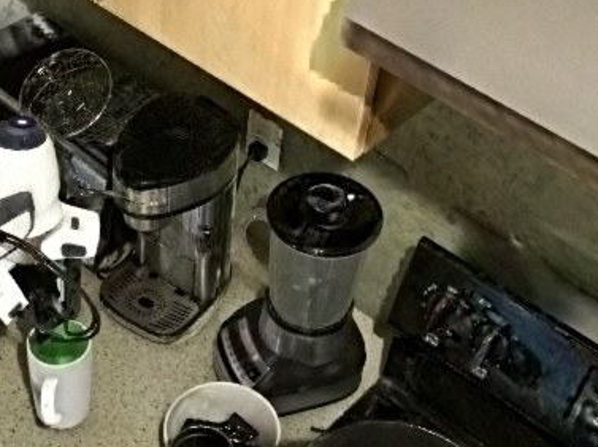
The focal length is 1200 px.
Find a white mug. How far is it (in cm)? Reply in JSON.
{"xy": [51, 381], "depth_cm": 156.0}
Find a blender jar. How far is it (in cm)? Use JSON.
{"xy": [303, 284], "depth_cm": 157.9}
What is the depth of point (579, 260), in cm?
153.7
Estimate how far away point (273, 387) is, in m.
1.682
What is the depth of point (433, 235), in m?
1.699
